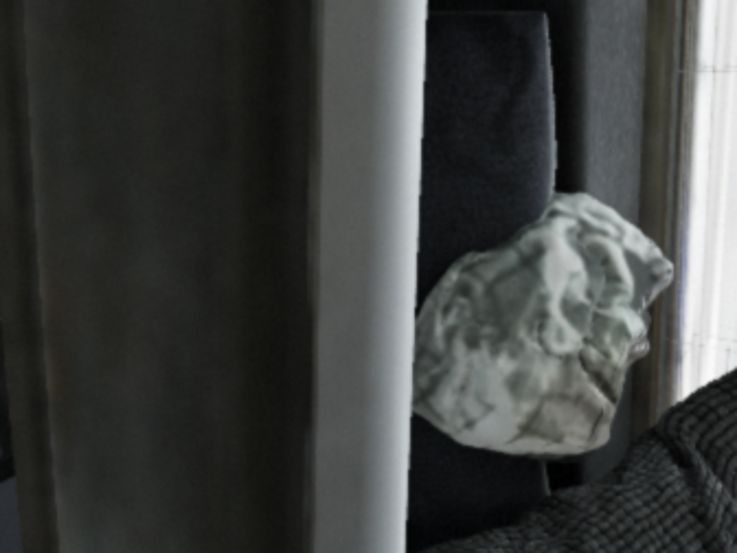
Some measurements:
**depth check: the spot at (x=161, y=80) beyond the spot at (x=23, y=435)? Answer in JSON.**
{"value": false}

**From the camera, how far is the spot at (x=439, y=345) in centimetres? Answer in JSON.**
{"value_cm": 67.0}

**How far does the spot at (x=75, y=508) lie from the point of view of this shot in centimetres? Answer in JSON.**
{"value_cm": 33.1}

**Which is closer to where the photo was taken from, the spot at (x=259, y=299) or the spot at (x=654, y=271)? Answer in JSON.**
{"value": "spot at (x=259, y=299)"}

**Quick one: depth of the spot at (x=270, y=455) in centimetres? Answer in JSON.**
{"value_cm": 17.7}

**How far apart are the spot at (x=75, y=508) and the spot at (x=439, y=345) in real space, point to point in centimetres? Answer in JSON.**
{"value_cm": 37.9}

